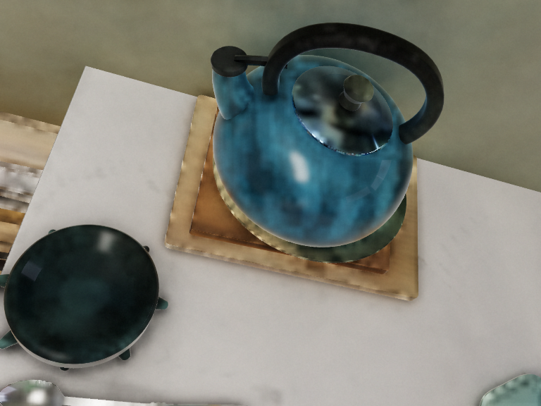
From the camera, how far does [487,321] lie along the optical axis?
2.046 ft

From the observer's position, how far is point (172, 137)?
62.8cm

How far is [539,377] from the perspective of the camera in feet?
1.94

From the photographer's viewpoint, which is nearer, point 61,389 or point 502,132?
point 61,389

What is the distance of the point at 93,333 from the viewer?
47.0 centimetres

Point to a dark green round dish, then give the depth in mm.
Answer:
(72, 272), 495 mm

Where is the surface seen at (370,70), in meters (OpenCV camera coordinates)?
(0.110, -0.145, 0.604)

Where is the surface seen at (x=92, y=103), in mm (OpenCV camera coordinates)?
(-200, -111, 619)

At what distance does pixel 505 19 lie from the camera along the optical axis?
1.741 feet

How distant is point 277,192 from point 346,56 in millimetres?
199

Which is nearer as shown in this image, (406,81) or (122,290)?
(122,290)

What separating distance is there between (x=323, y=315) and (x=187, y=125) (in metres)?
0.27

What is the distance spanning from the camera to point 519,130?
0.66 meters

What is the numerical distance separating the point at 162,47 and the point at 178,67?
3.1 centimetres

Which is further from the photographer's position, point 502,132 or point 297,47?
point 502,132

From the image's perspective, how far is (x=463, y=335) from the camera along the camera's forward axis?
0.60m

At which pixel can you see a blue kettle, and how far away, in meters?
[327,132], 0.476 meters

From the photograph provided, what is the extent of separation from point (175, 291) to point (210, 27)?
275 millimetres

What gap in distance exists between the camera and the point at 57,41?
2.024 feet
